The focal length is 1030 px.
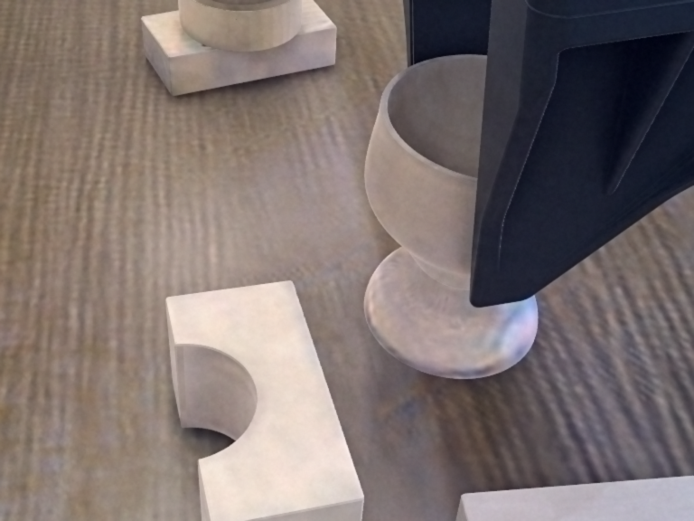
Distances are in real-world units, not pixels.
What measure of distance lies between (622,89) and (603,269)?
130mm

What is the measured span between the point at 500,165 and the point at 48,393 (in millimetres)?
135

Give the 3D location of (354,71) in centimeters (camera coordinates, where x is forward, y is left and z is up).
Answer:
(36.1, -0.3, 6.7)

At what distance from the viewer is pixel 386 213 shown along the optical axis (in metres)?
0.209

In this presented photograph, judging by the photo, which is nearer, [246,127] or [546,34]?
[546,34]

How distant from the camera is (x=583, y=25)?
0.452 feet

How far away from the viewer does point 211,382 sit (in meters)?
0.228

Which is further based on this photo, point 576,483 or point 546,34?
point 576,483

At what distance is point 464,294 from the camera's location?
0.232 metres

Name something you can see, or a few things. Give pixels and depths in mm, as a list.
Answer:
- light wooden arch block [230,371]: 222 mm
- wooden rectangular block [164,54]: 335 mm

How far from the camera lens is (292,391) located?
213mm

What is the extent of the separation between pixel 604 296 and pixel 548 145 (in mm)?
118

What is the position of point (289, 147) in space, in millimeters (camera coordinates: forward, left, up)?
(326, 18, 36)

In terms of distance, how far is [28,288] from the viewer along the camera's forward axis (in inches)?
10.74

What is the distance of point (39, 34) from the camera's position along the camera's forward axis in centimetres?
36.6

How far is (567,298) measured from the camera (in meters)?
0.283

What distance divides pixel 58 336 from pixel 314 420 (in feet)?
0.284

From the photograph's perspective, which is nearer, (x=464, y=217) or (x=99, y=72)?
(x=464, y=217)
